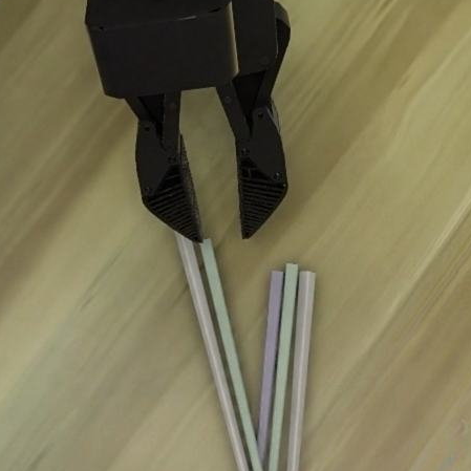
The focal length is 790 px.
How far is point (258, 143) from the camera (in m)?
0.413
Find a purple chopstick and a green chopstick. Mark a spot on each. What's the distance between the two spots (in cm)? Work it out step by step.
Purple chopstick: at (278, 285), depth ≈ 49.1 cm
Green chopstick: at (214, 278), depth ≈ 49.8 cm
Gap in the image plane ≈ 3.9 cm
Depth gap = 49.8 − 49.1 = 0.7 cm
Straight-line distance = √(gap in the image plane² + depth gap²) = √(3.9² + 0.7²) = 4.0 cm
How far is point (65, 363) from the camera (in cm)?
50.9
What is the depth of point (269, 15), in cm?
35.0
